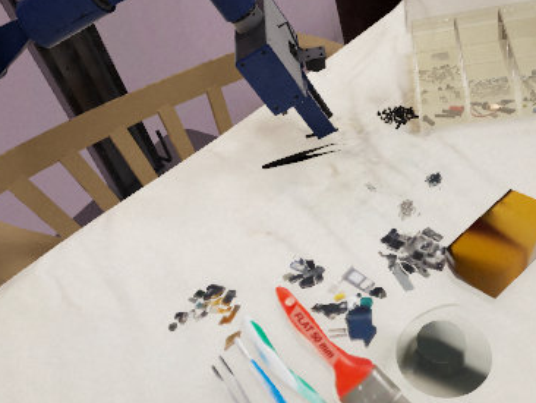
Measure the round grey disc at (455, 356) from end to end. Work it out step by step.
True size ≈ 8.1 cm
Endpoints: (395, 356), (491, 356)
Apparent size = 491 − 395 = 96 px
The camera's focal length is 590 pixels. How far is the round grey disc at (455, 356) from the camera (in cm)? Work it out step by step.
Distance = focal length × true size ÷ apparent size = 590 × 8.1 ÷ 96 = 49.8 cm
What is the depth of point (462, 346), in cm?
50.0
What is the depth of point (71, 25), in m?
0.631
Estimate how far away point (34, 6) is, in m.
0.623
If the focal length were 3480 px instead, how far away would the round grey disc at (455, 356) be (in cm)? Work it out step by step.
Distance = focal length × true size ÷ apparent size = 3480 × 8.1 ÷ 96 = 293.6 cm
